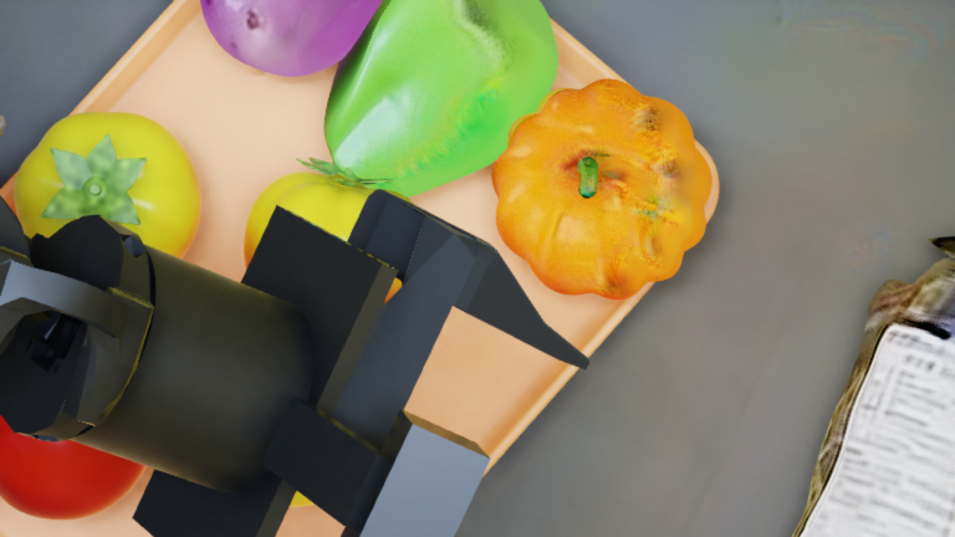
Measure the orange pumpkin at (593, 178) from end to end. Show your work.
Actual size ≈ 8.2 cm
Edge pixels: (551, 90), (645, 284)
Size in pixels = sqrt((645 - 551)^2 + (284 - 90)^2) = 216 px
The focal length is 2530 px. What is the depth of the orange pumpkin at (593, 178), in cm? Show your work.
Distance = focal length * actual size / size in pixels = 2530 * 8.2 / 216 = 96.0 cm
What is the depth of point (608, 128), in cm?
95.7
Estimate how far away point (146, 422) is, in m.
0.676
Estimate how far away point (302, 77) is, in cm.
103.0
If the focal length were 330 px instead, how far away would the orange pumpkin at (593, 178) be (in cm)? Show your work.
Distance = focal length * actual size / size in pixels = 330 * 8.2 / 216 = 12.5 cm
